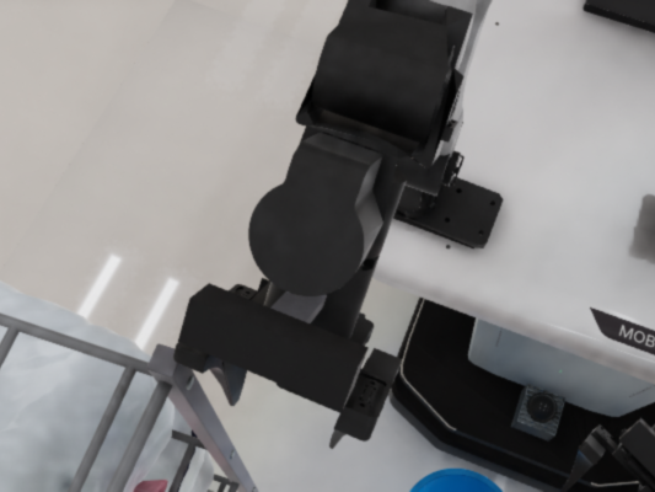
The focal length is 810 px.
> Say the depth of the metal rack at pixel x=188, y=392.
56.9 centimeters
> Please report the distance between the lens and the spot at pixel x=321, y=458.
154.6 centimeters
> Work out how much farther the spot at pixel x=317, y=54 lies from the camera than the spot at pixel x=439, y=54 does.
151.5 centimeters
> what is distance of the spot at pixel x=621, y=127 to the camera
97.6 centimeters
> Is the spot at pixel x=26, y=408 farther from the camera than the spot at pixel x=149, y=156, or is it the other way around?
the spot at pixel x=149, y=156
> Compute the norm of the vector from the metal rack at pixel x=188, y=392 to the spot at pixel x=46, y=401.
20.2 centimeters
